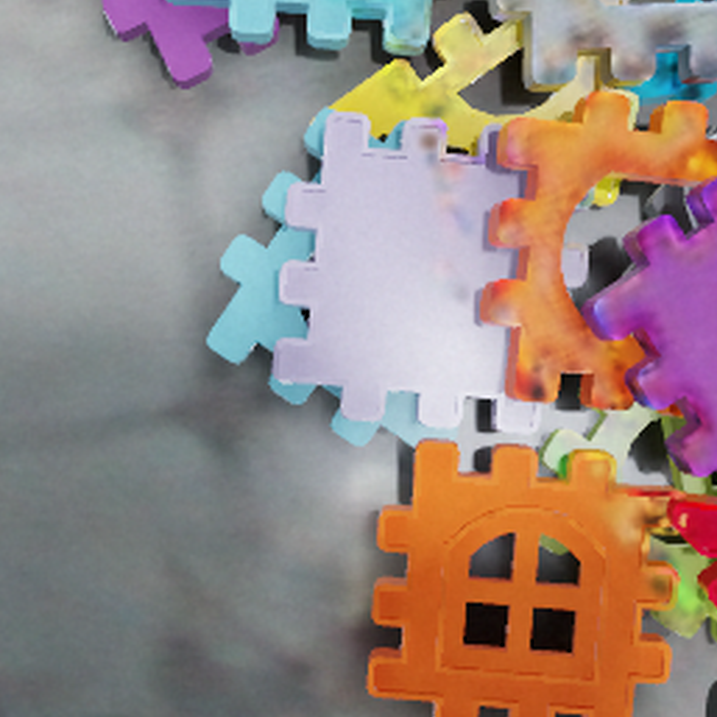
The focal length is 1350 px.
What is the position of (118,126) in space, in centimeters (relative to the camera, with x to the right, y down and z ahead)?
(-4.5, -4.3, 25.7)

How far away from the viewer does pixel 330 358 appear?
245 millimetres

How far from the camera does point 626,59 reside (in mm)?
245

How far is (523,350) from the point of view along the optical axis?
9.36 inches

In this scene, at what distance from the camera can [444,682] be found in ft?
0.813

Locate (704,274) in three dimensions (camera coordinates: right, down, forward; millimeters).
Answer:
(58, -14, 237)

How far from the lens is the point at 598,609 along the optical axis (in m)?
0.246

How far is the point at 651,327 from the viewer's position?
0.235m

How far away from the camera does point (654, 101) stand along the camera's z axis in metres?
0.259

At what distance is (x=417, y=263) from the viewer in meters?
0.247

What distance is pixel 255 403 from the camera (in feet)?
0.837
